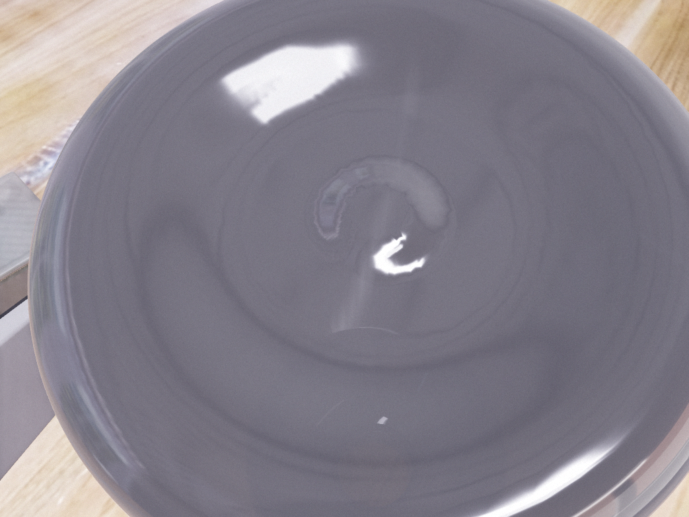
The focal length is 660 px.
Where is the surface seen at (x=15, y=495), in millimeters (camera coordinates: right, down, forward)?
(-148, 107, 296)

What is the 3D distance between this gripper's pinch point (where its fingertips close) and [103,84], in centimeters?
41.6

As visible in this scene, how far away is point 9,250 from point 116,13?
10.52 inches

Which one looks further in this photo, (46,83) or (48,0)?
(48,0)

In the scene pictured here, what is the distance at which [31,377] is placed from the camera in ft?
0.209

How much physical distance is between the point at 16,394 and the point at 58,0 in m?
0.529

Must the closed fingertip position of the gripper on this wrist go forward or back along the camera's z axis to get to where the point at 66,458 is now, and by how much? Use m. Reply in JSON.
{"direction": "forward", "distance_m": 0.211}

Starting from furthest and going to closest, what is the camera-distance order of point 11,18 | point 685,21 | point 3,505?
point 685,21 → point 11,18 → point 3,505

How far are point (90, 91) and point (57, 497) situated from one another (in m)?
0.274

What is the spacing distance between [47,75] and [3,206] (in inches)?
6.81

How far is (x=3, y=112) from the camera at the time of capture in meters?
0.435

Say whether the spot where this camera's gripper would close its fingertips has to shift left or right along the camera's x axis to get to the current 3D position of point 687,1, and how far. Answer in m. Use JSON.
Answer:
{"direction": "right", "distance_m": 0.283}

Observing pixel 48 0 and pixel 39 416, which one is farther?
pixel 48 0

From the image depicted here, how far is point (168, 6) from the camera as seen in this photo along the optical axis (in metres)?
0.510

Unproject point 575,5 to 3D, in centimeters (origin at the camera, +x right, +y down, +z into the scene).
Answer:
(19.0, -20.8, 54.0)

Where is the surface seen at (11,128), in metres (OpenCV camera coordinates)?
(-0.216, -0.084, 0.427)

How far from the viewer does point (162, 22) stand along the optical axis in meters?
0.498

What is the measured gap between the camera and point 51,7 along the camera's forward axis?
501 millimetres

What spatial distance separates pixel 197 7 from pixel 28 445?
0.503 meters

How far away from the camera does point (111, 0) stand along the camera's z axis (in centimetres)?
51.1

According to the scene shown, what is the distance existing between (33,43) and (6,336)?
487mm

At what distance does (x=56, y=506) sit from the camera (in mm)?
294

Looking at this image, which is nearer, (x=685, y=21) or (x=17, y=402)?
(x=17, y=402)

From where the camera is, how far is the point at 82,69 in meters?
0.463

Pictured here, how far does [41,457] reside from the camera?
0.307 metres

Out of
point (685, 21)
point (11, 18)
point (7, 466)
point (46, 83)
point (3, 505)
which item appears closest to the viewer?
point (7, 466)

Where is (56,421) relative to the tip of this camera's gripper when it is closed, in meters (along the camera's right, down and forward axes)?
(-0.143, 0.078, 0.221)
